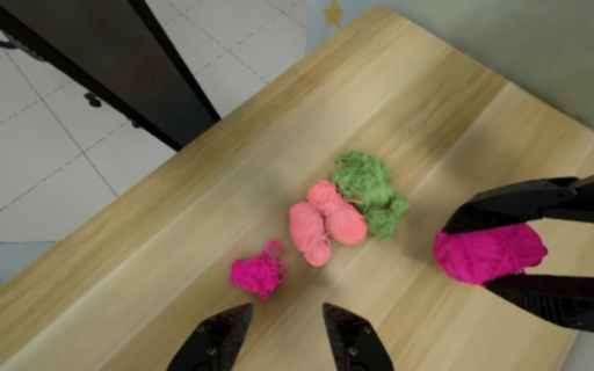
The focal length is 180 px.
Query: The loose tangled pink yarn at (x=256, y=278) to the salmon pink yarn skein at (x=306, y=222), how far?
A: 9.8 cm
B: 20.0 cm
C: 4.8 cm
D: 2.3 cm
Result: A
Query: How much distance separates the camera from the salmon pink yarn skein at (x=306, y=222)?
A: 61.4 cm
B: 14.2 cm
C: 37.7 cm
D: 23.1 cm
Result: D
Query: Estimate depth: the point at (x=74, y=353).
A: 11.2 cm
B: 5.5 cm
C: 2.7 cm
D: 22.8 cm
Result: D
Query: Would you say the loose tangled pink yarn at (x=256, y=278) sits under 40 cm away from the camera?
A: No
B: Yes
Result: B
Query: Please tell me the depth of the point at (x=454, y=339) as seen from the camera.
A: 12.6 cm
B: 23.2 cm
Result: B
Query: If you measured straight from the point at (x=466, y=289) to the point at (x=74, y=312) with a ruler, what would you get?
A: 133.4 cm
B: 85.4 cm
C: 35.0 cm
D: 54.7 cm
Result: D
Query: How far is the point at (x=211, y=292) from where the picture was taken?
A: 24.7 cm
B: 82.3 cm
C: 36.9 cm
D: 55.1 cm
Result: A
